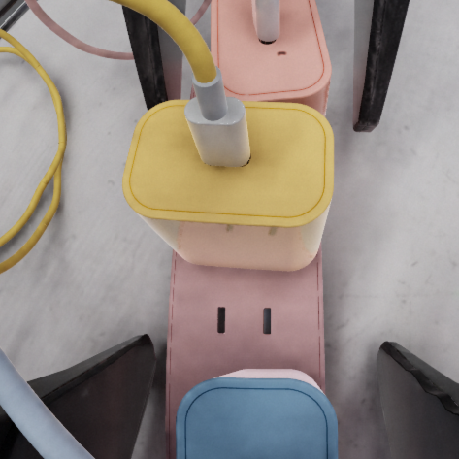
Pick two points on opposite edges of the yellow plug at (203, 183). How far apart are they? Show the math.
Physical size ~ 4.3 cm
Edge pixels: (122, 180), (333, 188)
Size in the image = sqrt((333 - 122)**2 + (188 - 180)**2) = 211 px
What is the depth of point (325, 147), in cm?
8.1
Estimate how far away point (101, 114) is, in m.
0.17
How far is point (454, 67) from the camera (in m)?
0.18
